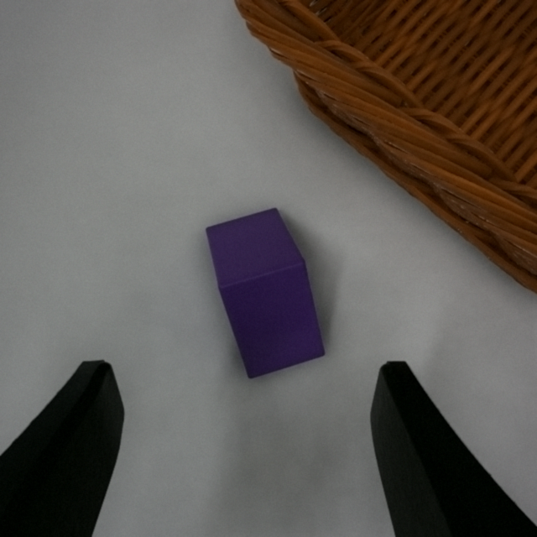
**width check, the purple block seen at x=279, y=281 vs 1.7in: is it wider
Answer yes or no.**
no

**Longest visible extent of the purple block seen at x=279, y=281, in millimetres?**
Best guess, 58mm.

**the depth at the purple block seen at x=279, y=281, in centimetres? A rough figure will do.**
Estimated at 14cm.

